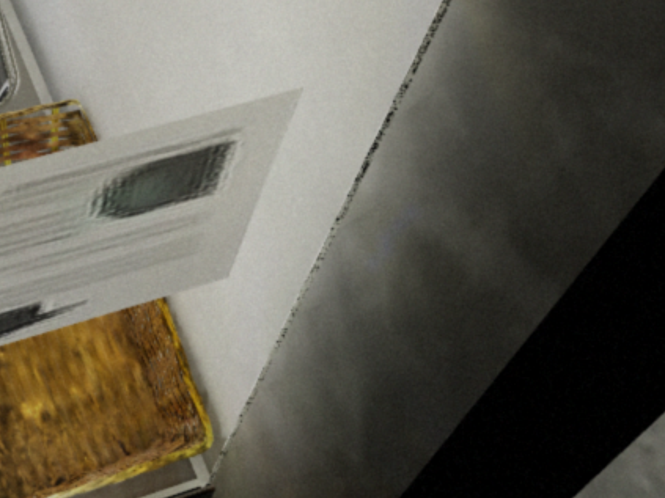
Let me check the distance from the surface at (x=500, y=292) to the surface at (x=370, y=267). In meters, please.

Straight-line distance, the surface at (x=500, y=292) to the surface at (x=370, y=267): 0.104 metres.

Any idea how far the surface at (x=470, y=65) is from the surface at (x=115, y=241)? In meters, please.

Straight-line distance, the surface at (x=470, y=65) to the surface at (x=115, y=241): 0.150 metres.

Can you tell how far the surface at (x=359, y=11) is from the camera? In meters, please.

Measured from the camera, the surface at (x=359, y=11) is 0.638 metres away.

Which object has the greater depth, the surface at (x=576, y=281) or the surface at (x=370, y=267)?

Between the surface at (x=370, y=267) and the surface at (x=576, y=281), the one that lies farther from the camera is the surface at (x=370, y=267).

What's the range from the camera to the surface at (x=440, y=357)? In meters, please.

The range from the camera to the surface at (x=440, y=357) is 0.657 metres.

So how far away from us is the surface at (x=470, y=65) in this picture? In meters, please.

The distance between the lens and the surface at (x=470, y=65) is 0.573 metres.

What's the distance to the surface at (x=115, y=241) from the camera position? In meters, please.

The distance between the camera and the surface at (x=115, y=241) comes out to 0.629 metres.

What's the 3D distance the surface at (x=359, y=11) to the surface at (x=576, y=281)? In meters, please.

The surface at (x=576, y=281) lies at a distance from the surface at (x=359, y=11) of about 0.146 metres.

